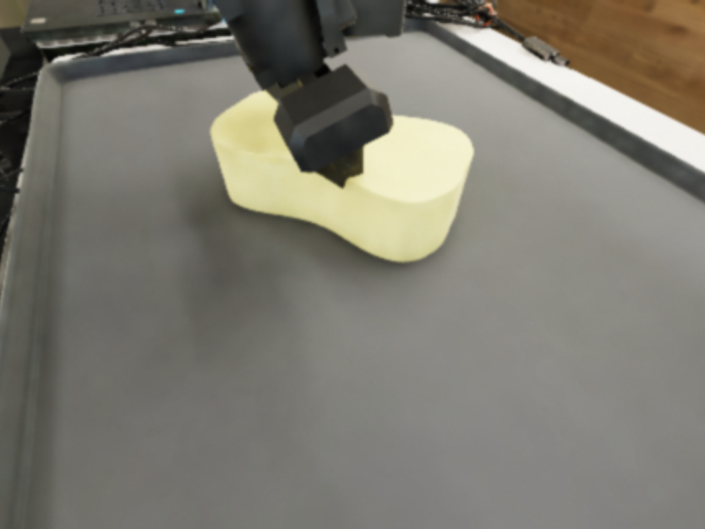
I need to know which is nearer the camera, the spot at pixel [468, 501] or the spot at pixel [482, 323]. The spot at pixel [468, 501].
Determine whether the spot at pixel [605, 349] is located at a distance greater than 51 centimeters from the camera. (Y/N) N.
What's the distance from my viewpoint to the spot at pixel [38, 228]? 32.0 centimeters.
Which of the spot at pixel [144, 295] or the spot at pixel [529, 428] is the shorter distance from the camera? The spot at pixel [529, 428].
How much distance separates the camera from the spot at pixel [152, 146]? 41.5 centimeters.
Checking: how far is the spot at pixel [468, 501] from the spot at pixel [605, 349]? 14.8 centimeters.
